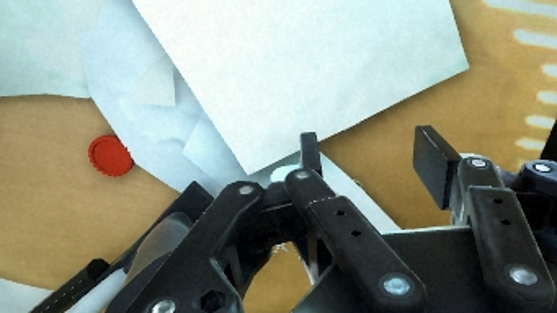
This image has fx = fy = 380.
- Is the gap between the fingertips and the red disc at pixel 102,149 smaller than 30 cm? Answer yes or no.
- yes
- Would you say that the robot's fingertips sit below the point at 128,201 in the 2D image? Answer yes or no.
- No.
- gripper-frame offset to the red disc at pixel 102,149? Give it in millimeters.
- Move the gripper 170 mm to the left, 45 mm down and 100 mm forward.
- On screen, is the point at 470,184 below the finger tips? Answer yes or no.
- Yes.
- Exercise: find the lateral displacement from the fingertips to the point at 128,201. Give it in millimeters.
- Best guess: 162 mm to the left.
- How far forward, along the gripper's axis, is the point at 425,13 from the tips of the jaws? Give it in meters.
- I'd say 0.084 m.
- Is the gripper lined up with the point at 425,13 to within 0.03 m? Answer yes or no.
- no
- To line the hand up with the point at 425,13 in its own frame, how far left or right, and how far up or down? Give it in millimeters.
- The in-plane displacement from the gripper axis to the point at 425,13 amounts to 51 mm to the right and 48 mm up.
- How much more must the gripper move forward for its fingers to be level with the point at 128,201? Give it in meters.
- 0.102 m more.
